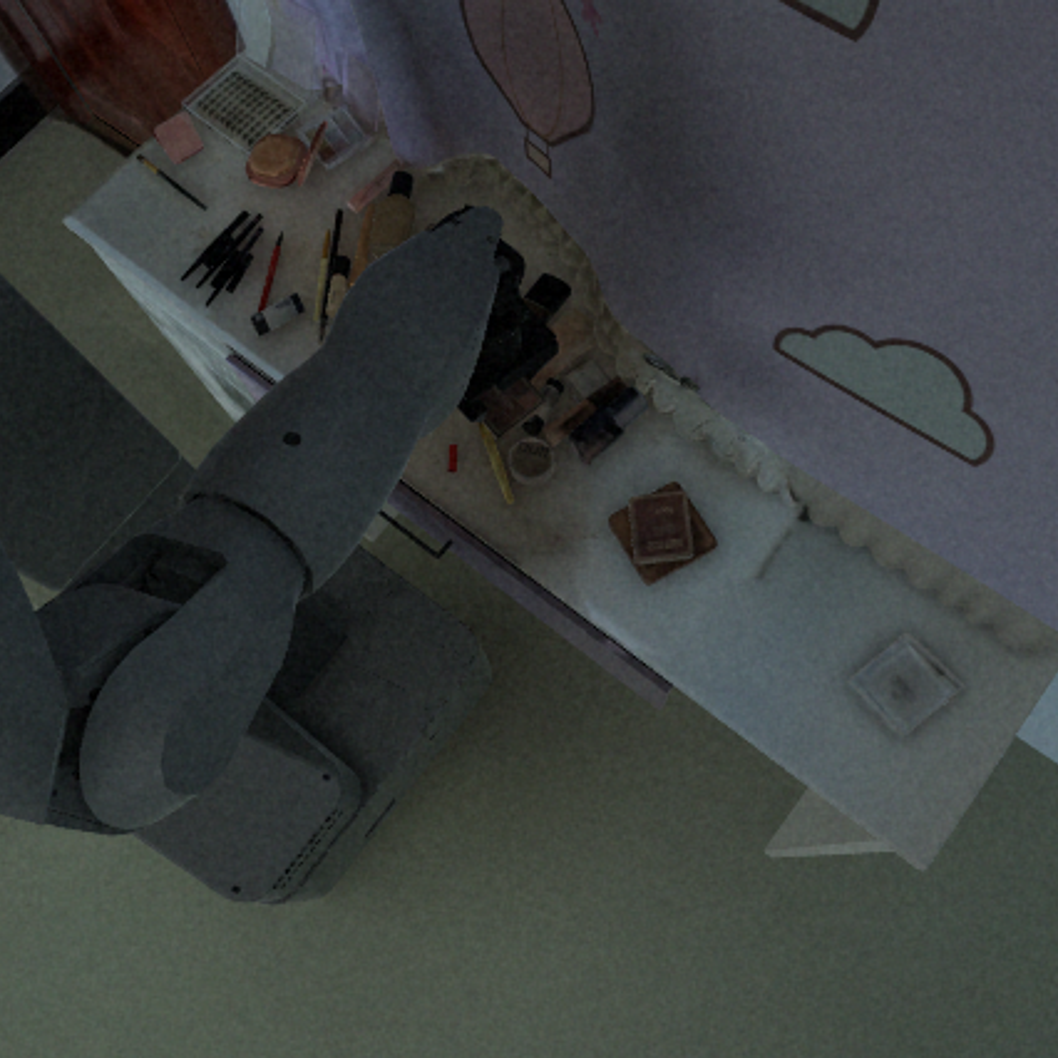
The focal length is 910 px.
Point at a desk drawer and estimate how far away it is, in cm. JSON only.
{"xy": [607, 644], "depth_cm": 91.0}
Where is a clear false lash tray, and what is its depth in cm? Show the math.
Pixel: (271, 40)
Edges: (225, 139), (293, 17)
Size in pixels = sqrt((293 - 225)^2 + (139 - 17)^2) = 140 px
Real size: about 16.7 cm
Distance from the camera = focal length * real size / size in pixels = 910 * 16.7 / 140 = 108.5 cm
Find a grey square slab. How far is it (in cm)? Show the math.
Pixel: (897, 691)
Edges: (874, 714), (933, 656)
Size in pixels = sqrt((933 - 874)^2 + (714 - 656)^2) = 83 px
Real size: about 8.0 cm
Distance from the camera = focal length * real size / size in pixels = 910 * 8.0 / 83 = 87.7 cm
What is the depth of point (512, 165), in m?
1.039
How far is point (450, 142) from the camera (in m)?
1.058
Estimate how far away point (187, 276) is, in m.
1.095
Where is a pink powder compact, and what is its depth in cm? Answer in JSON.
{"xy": [294, 172], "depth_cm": 111.8}
